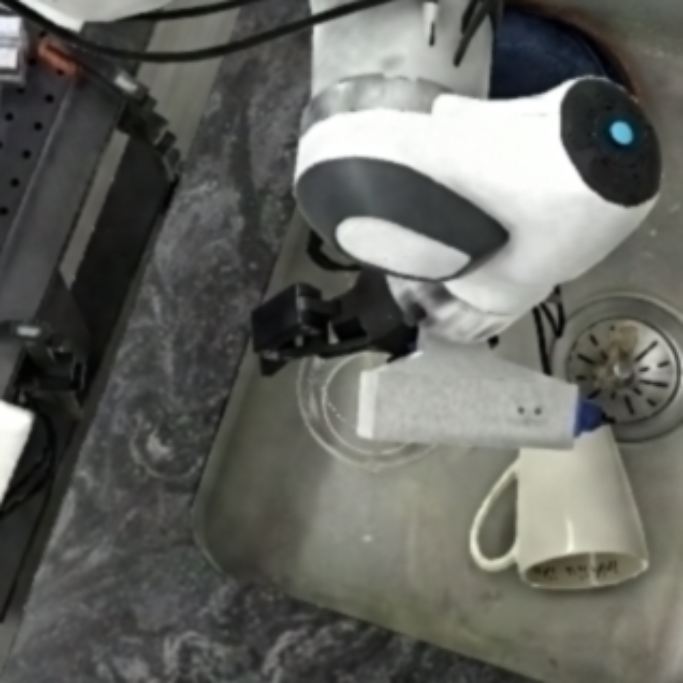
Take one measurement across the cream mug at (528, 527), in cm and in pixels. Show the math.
Actual size ≈ 12.2 cm
Edge pixels: (470, 544), (633, 497)
Size in the image = sqrt((633 - 470)^2 + (544 - 497)^2) = 170 px
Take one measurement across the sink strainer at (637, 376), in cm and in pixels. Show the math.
Actual size ≈ 8.3 cm
Edge pixels: (580, 338), (669, 398)
Size in the image = sqrt((669 - 580)^2 + (398 - 338)^2) = 107 px
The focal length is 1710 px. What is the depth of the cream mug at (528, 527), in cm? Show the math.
Depth = focal length * actual size / size in the image = 1710 * 12.2 / 170 = 122.7 cm
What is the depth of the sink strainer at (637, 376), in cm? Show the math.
Depth = focal length * actual size / size in the image = 1710 * 8.3 / 107 = 132.6 cm
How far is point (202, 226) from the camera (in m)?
1.240
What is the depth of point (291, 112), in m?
1.259
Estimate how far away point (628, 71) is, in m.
1.365
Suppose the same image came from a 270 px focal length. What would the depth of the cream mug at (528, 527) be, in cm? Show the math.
Depth = focal length * actual size / size in the image = 270 * 12.2 / 170 = 19.4 cm
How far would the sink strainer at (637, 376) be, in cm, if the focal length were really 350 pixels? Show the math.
Depth = focal length * actual size / size in the image = 350 * 8.3 / 107 = 27.1 cm
